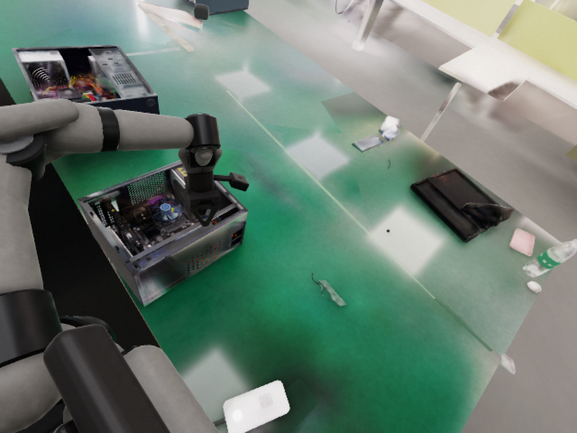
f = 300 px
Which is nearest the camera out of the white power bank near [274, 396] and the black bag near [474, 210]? The white power bank is in front.
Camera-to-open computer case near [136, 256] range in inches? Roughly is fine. It's 29 inches away.
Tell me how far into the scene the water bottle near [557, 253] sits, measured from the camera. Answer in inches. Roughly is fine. Roughly 44 inches.
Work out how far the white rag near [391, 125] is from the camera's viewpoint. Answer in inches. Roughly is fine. The white rag near [391, 125] sits about 66 inches away.
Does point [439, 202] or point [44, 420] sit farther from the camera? The more distant is point [439, 202].
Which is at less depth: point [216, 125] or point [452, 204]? It looks like point [216, 125] is nearer.
